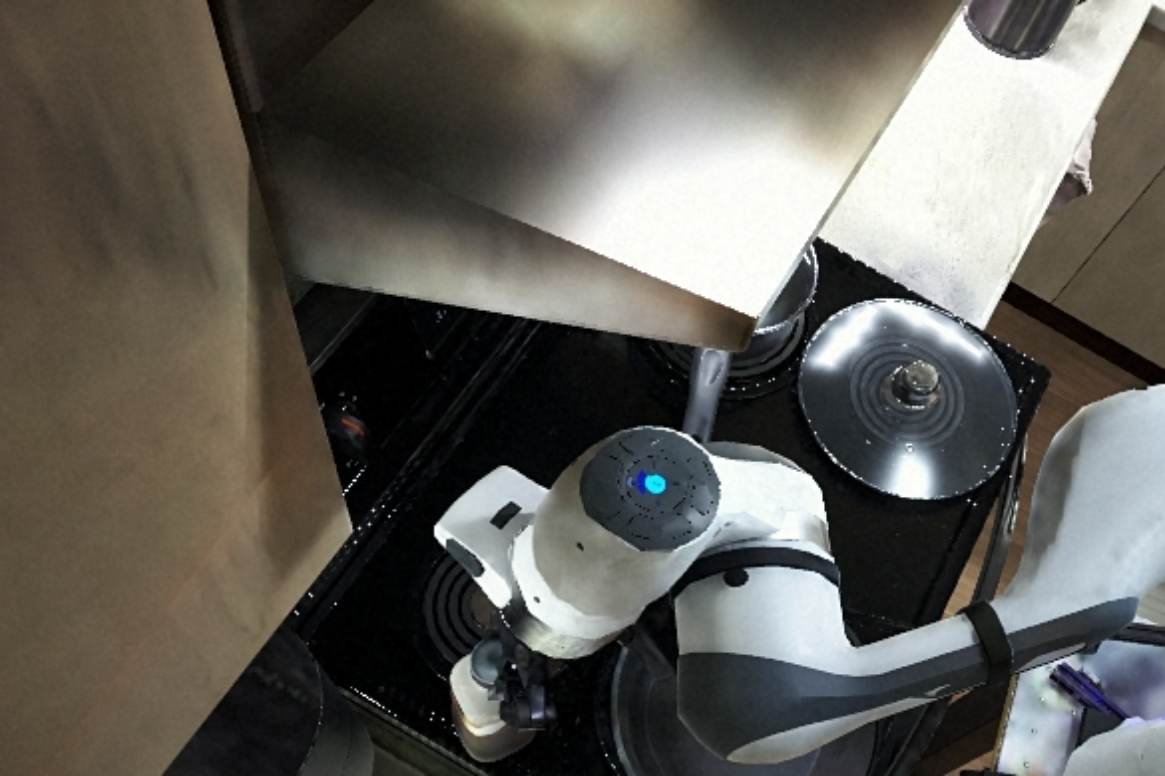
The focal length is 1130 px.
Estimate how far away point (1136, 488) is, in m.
0.61
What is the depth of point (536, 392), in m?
1.25
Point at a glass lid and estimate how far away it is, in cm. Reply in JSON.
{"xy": [925, 420], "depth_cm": 128.4}
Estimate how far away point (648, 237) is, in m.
0.38
